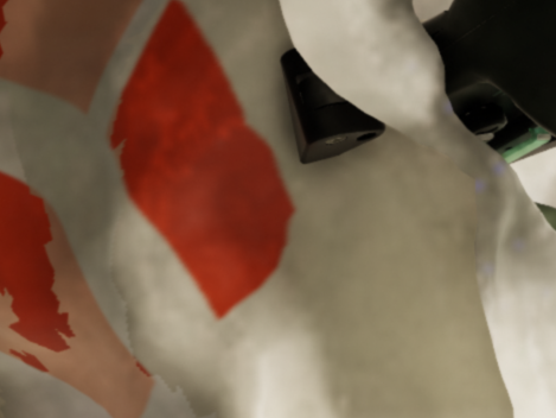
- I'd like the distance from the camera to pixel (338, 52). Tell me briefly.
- I'd say 0.306 metres.
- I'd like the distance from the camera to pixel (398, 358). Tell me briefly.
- I'd say 0.367 metres.
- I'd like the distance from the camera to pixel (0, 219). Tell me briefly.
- I'd say 0.375 metres.
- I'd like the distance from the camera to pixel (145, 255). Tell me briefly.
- I'd say 0.346 metres.
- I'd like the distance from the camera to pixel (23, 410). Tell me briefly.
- I'd say 0.436 metres.
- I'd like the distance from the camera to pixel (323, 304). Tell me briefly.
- I'd say 0.357 metres.
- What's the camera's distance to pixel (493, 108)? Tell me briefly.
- Looks like 0.350 metres.
